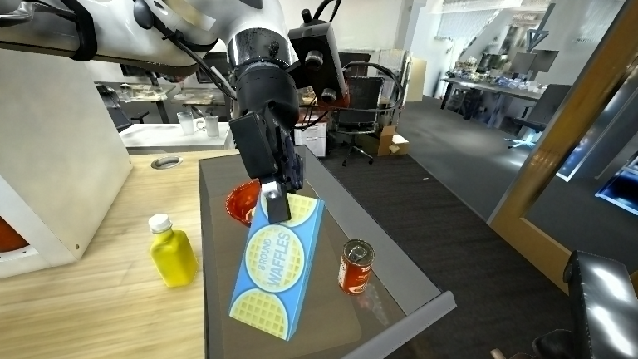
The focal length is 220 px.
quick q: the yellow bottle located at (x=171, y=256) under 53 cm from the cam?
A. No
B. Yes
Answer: B
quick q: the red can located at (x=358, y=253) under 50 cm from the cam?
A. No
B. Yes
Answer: B
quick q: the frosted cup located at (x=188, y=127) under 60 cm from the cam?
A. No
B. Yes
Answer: A
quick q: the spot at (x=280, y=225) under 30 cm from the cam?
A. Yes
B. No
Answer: A
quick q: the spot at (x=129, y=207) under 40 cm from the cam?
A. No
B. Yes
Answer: A
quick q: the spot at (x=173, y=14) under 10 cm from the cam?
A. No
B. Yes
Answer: A
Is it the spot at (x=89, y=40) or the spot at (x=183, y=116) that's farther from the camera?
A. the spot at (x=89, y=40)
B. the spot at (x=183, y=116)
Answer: B
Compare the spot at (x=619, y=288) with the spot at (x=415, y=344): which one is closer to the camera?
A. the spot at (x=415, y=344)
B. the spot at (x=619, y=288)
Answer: B
